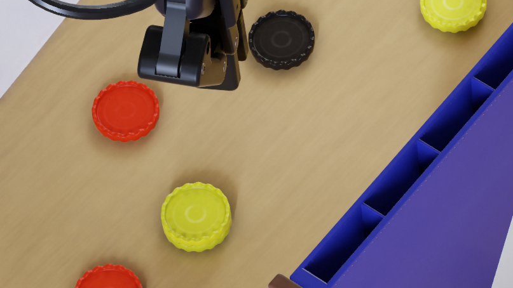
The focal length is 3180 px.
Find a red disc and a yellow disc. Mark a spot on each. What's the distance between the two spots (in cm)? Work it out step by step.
Red disc: at (128, 111), depth ≈ 150.7 cm
Yellow disc: at (456, 2), depth ≈ 153.4 cm
Difference in the image plane ≈ 16.4 cm
Depth difference = 153.4 - 150.7 = 2.7 cm
Total distance = sqrt(difference in the image plane^2 + depth difference^2) = sqrt(16.4^2 + 2.7^2) = 16.6 cm
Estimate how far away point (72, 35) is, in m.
1.538
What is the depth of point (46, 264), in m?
1.467
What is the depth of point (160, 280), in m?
1.459
